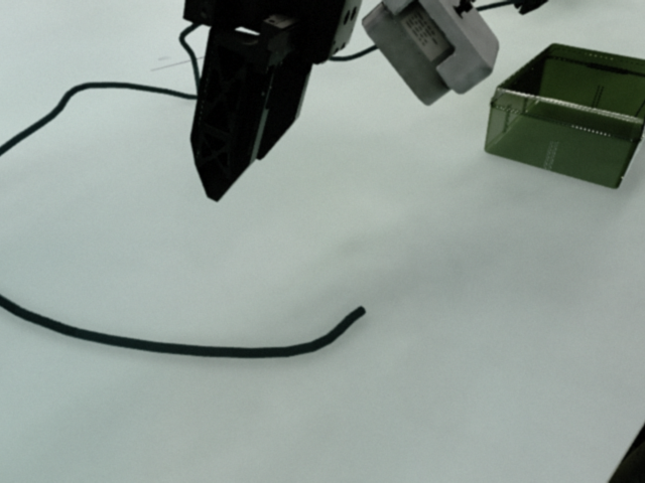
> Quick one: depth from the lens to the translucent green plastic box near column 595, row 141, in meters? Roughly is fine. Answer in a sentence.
The estimated depth of the translucent green plastic box near column 595, row 141 from the camera is 0.44 m.
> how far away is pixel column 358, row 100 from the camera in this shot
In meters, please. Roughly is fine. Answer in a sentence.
Pixel column 358, row 100 is at a depth of 0.59 m.
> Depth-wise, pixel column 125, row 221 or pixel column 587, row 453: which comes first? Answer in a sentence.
Of pixel column 125, row 221 and pixel column 587, row 453, the lower depth value goes to pixel column 587, row 453.
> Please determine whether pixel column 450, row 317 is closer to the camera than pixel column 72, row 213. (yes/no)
yes
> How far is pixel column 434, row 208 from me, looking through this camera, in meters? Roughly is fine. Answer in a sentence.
In this image, the depth of pixel column 434, row 208 is roughly 0.42 m.
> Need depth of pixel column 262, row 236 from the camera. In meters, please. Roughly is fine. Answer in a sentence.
In camera coordinates, pixel column 262, row 236 has a depth of 0.39 m.
